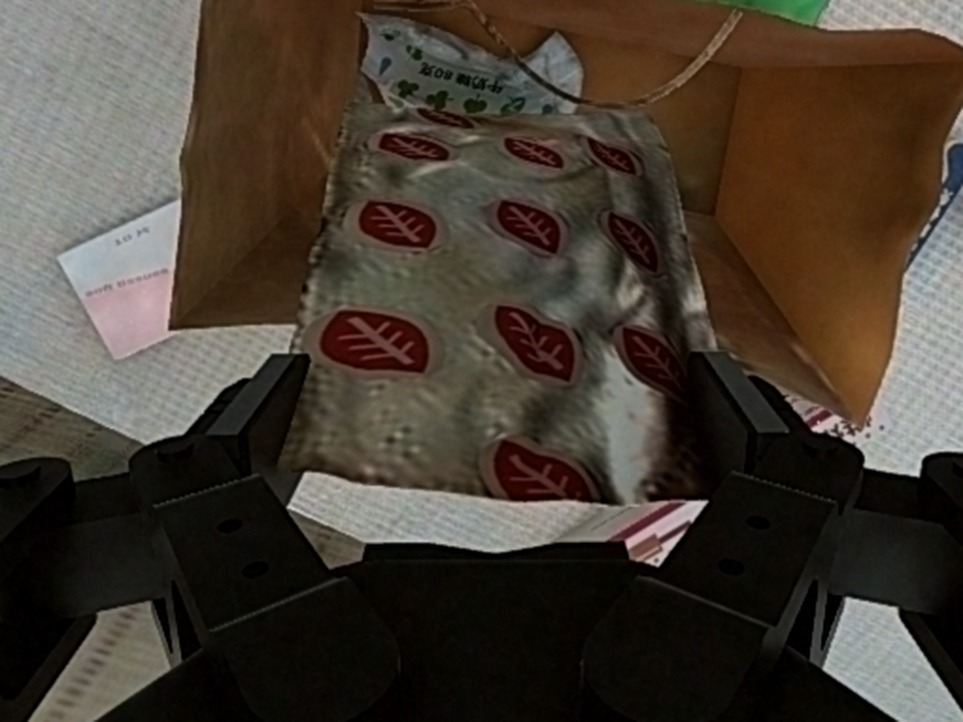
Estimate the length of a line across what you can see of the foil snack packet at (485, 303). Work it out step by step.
True span ≈ 9.3 cm
Endpoints: (300, 297), (707, 312)
Span in pixels = √((707 - 300)² + (312 - 297)²) = 407 px
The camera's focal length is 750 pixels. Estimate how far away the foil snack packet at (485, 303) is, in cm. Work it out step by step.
Distance = focal length · true span / span in pixels = 750 · 9.3 / 407 = 17.1 cm
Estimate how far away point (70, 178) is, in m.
0.535
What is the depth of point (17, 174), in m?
0.534
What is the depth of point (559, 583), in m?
0.081
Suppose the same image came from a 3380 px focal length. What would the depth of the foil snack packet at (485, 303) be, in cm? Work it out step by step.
Distance = focal length · true span / span in pixels = 3380 · 9.3 / 407 = 77.2 cm
